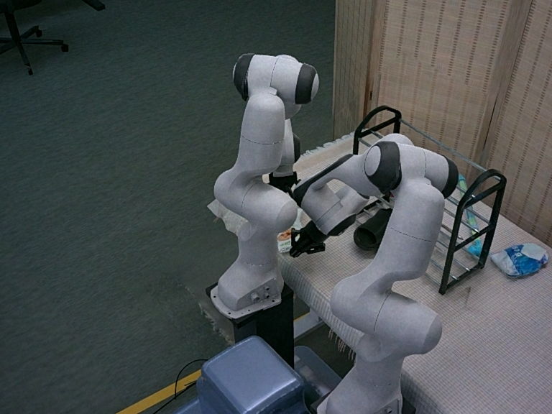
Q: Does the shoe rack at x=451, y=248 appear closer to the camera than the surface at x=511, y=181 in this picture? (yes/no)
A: Yes
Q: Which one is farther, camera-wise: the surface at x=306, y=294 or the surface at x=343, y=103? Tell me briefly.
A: The surface at x=343, y=103 is farther.
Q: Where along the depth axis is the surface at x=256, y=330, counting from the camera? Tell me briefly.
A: I'd estimate 1.97 metres.
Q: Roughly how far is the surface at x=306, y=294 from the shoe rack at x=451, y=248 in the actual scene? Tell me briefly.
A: The distance is about 0.47 metres.
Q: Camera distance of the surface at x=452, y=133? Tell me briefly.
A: That's 2.48 metres.
